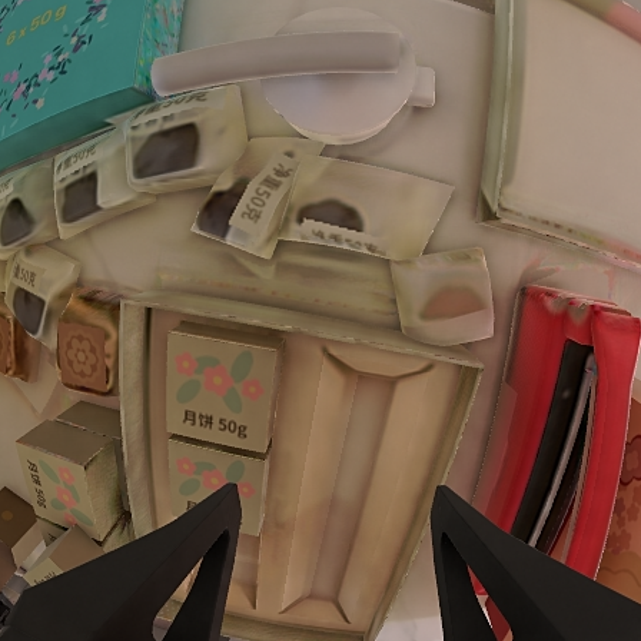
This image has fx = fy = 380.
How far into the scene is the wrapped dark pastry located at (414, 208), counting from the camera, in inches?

11.4 inches

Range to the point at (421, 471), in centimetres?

31.0 centimetres

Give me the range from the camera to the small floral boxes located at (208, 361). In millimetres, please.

277 millimetres

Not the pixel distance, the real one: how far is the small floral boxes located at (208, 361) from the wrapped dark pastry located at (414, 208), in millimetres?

199 millimetres

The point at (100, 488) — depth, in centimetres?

27.5 centimetres

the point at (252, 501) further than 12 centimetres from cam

yes

